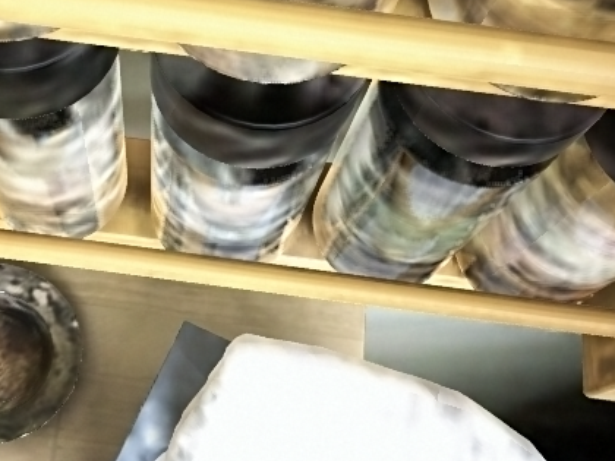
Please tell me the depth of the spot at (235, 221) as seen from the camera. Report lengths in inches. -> Roughly 9.3 inches.
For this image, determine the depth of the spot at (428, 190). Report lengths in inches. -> 8.5 inches or so.
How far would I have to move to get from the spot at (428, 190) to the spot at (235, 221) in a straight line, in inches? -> Looks like 1.9 inches.
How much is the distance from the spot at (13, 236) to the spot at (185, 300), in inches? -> I get 10.0 inches.
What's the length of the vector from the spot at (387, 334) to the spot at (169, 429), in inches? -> The distance is about 14.4 inches.
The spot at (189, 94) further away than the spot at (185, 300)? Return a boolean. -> False
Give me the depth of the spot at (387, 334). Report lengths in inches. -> The depth is 27.3 inches.
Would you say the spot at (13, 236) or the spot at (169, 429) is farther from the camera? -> The spot at (169, 429), it's more distant.
